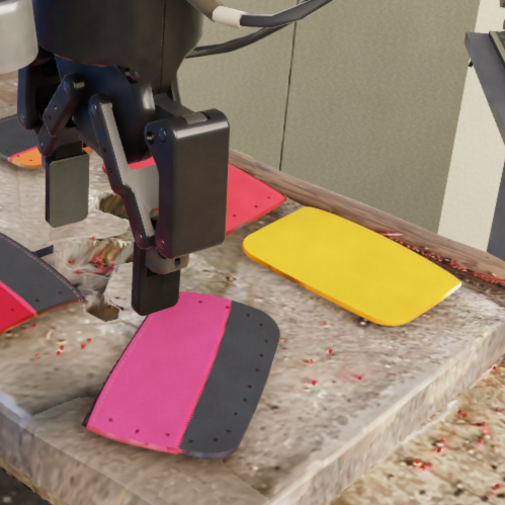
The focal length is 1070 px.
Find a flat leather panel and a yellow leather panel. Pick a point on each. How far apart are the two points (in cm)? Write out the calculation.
Flat leather panel: at (165, 385), depth ≈ 50.2 cm
Yellow leather panel: at (382, 288), depth ≈ 58.6 cm
Difference across the image ≈ 12.3 cm
Depth difference = 58.6 - 50.2 = 8.4 cm
Distance = sqrt(difference across the image^2 + depth difference^2) = sqrt(12.3^2 + 8.4^2) = 14.9 cm
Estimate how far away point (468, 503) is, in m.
0.490
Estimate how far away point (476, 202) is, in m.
1.641
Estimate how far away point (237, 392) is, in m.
0.504
